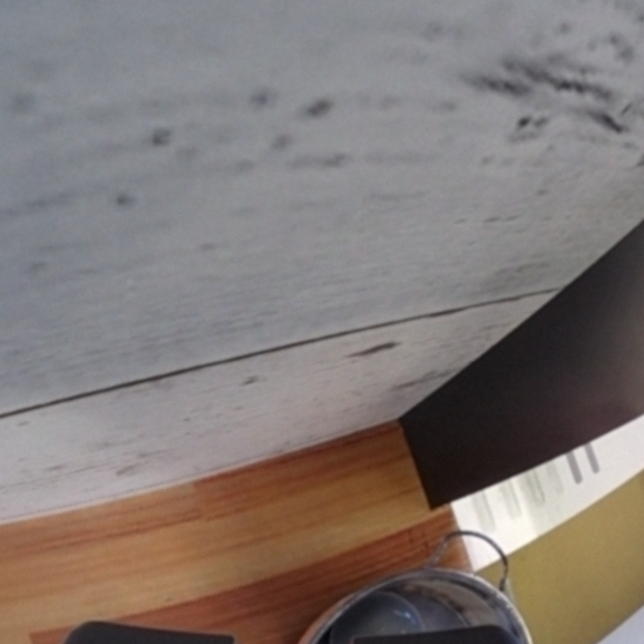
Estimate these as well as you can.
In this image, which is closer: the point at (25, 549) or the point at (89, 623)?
Closer: the point at (89, 623)

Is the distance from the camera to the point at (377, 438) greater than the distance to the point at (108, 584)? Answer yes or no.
yes

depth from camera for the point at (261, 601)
Depth: 15.8 centimeters.

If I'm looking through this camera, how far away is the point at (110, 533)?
15.6 centimeters from the camera.

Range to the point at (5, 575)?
About 13.3 centimeters from the camera.

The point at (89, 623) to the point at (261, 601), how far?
About 14.2 centimeters, straight-line.

